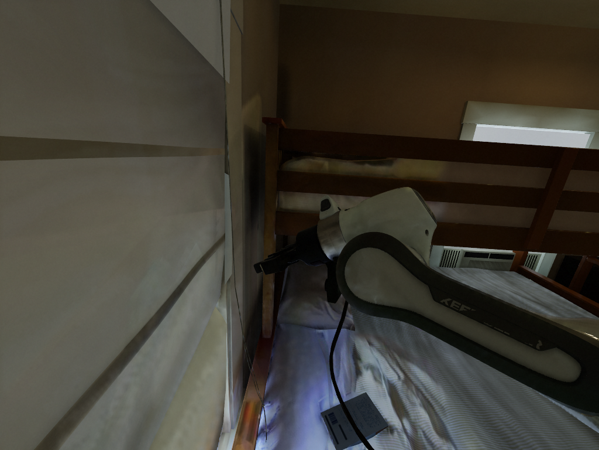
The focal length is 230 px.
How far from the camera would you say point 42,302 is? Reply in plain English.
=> The distance from the camera to point 42,302 is 17.1 cm.
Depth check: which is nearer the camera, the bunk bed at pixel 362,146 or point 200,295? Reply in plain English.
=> Of the bunk bed at pixel 362,146 and point 200,295, the shallower in depth is point 200,295.
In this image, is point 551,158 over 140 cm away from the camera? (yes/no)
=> no
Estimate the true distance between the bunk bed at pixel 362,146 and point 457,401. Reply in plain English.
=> As the crow flies, the bunk bed at pixel 362,146 to point 457,401 is 102.2 cm.
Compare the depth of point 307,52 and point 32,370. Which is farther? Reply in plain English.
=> Of point 307,52 and point 32,370, the one farther from the camera is point 307,52.
